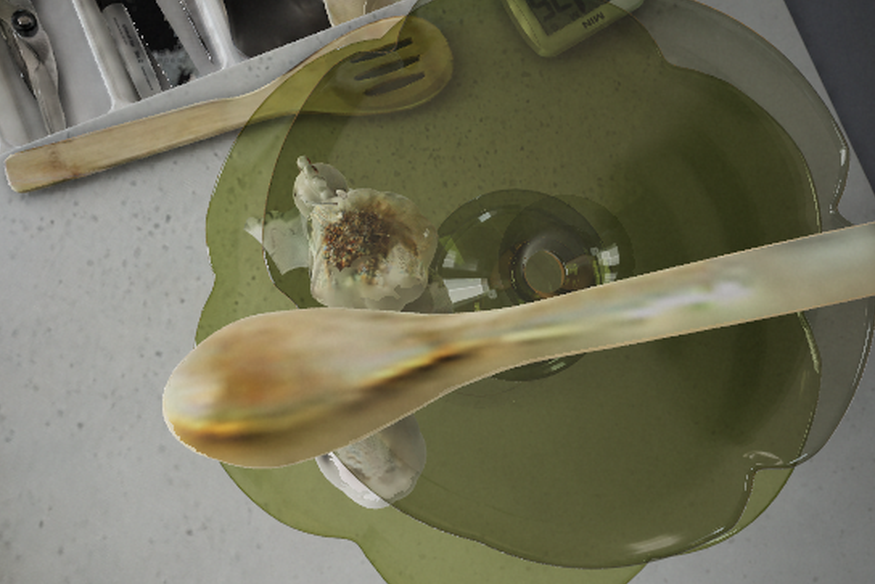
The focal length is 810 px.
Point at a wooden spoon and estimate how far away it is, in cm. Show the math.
Location: (222, 385)
Opposite edges: (162, 407), (845, 302)
Apparent size = sqrt((845 - 162)**2 + (407 - 302)**2) = 691 px
Real size ~ 22.5 cm
Distance = focal length * real size / apparent size = 810 * 22.5 / 691 = 26.4 cm
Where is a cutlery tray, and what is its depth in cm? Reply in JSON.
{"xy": [224, 20], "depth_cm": 63.3}
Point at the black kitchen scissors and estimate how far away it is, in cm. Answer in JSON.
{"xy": [45, 86], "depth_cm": 65.8}
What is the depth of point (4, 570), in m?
0.48
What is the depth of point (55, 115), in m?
0.66
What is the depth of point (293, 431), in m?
0.25
